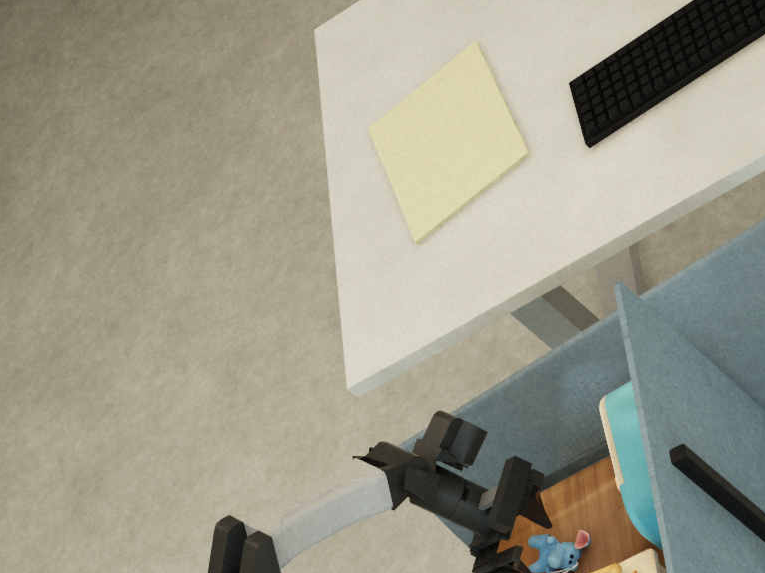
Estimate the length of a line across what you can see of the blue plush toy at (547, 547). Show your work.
Physical size ≈ 7.0 cm
Opposite edges: (528, 538), (577, 563)
Size in the image = √((577 − 528)² + (563 − 538)²) = 55 px
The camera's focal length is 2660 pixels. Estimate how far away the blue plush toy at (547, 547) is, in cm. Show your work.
Depth = focal length × physical size ÷ size in the image = 2660 × 7.0 ÷ 55 = 338.5 cm
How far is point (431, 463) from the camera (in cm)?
328.6
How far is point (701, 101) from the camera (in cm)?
358.1
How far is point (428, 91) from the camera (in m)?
3.962
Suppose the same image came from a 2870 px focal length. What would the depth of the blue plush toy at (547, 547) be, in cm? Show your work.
Depth = focal length × physical size ÷ size in the image = 2870 × 7.0 ÷ 55 = 365.3 cm
